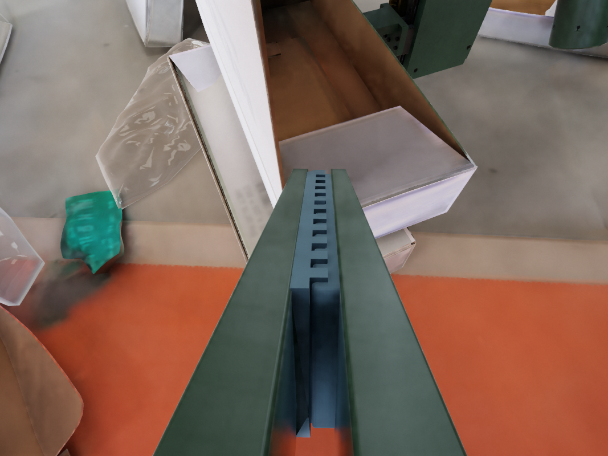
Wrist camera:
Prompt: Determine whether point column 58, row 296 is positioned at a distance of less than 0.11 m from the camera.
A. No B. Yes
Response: A

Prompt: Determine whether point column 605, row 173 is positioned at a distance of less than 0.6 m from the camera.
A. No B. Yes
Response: B

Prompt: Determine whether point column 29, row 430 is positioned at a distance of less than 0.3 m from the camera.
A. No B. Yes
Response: B

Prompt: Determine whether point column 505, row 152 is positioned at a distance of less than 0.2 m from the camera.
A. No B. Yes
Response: A

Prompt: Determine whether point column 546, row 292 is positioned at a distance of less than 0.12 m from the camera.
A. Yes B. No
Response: B

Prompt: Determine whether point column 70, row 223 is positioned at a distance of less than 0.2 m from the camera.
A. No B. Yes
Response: A

